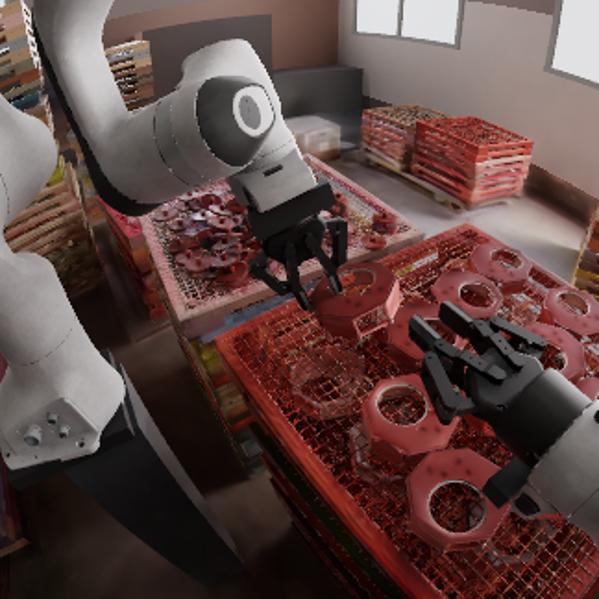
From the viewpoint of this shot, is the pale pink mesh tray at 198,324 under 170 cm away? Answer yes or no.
yes
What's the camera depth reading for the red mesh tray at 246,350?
about 65.5 cm
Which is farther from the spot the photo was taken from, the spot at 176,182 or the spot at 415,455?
the spot at 415,455
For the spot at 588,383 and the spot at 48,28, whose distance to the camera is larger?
the spot at 588,383
